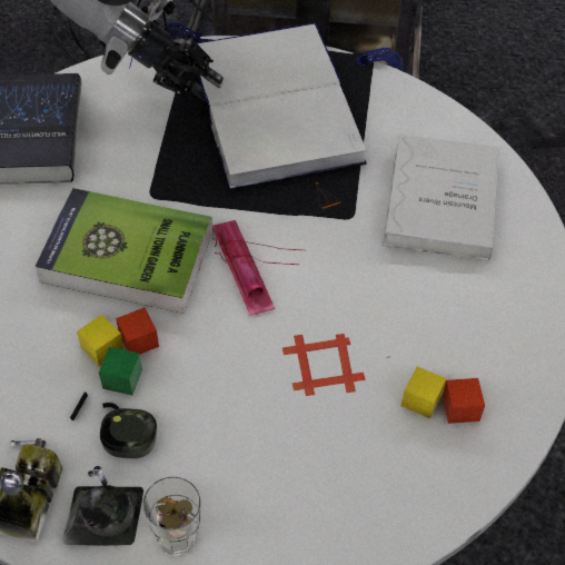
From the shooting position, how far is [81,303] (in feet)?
5.742

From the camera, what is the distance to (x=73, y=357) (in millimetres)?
1688

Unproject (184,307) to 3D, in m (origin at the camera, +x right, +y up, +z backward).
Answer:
(-0.161, -0.041, -1.729)

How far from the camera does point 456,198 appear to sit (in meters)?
1.844

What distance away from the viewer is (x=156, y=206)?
1819 millimetres

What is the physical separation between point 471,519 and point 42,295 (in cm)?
78.1

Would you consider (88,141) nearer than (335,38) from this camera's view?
Yes

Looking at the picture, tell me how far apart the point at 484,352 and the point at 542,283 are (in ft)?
0.588

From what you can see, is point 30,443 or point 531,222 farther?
point 531,222

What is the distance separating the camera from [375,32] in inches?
109.87

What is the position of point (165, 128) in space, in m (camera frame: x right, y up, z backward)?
(-0.221, 0.290, -1.987)

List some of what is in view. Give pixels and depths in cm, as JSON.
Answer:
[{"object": "open book", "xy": [285, 116], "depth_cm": 195.4}, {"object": "black mat", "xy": [179, 175], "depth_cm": 191.6}, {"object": "yellow cube", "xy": [430, 392], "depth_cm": 160.2}, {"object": "small olive green vice", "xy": [21, 488], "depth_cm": 144.6}, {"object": "white book", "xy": [436, 176], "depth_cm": 187.3}]

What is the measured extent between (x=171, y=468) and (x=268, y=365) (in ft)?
0.759

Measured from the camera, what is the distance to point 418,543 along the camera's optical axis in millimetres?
1512

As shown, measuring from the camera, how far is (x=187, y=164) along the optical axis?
6.339 ft

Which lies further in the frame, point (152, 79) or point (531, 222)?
point (152, 79)

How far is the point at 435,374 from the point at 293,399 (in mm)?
224

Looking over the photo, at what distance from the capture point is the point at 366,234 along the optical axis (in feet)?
6.049
